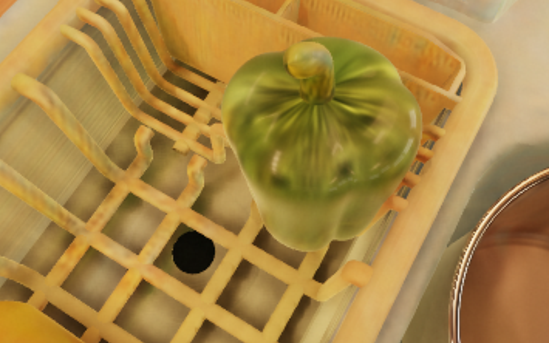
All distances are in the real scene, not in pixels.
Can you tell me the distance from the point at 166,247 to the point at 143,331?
0.105 ft

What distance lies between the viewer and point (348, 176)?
10.5 cm

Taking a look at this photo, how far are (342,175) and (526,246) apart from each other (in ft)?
0.363

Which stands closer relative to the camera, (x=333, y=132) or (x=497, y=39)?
(x=333, y=132)

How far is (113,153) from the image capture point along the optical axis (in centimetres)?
19.5

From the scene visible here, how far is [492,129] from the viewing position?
0.446 feet

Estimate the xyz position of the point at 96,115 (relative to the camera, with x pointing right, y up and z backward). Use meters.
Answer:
(-0.070, 0.022, -0.182)

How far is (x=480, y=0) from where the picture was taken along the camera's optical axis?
14.6 centimetres

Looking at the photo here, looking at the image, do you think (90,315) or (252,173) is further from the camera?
(90,315)

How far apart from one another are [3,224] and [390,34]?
14.6 centimetres

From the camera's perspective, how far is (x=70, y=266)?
16.8 cm

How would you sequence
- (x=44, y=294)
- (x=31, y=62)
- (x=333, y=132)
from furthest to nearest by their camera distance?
(x=44, y=294)
(x=31, y=62)
(x=333, y=132)

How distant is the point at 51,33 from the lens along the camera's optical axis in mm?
145

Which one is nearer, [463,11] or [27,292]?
[463,11]

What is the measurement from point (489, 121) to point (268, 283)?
0.304ft

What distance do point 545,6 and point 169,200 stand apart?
0.144 metres

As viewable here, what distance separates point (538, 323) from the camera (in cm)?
16.5

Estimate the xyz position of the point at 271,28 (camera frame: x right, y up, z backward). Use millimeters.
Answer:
(-1, 45, -148)

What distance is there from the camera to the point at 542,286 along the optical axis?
0.558 ft

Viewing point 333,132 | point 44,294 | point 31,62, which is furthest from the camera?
point 44,294

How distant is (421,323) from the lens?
13.8 cm

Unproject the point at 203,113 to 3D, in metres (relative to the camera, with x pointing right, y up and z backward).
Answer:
(-0.027, 0.022, -0.178)
